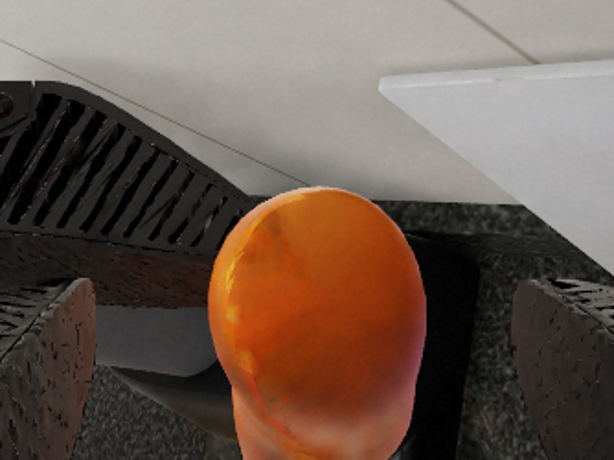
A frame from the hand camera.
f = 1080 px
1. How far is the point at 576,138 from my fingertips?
15.1 inches
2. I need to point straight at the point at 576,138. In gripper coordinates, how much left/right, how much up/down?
5.5 inches right, 3.0 inches down
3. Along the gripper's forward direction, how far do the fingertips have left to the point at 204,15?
14.7 inches
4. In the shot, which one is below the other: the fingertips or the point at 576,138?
the fingertips
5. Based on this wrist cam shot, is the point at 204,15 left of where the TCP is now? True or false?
true
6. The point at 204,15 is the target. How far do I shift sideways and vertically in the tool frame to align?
1.1 inches left, 0.9 inches down
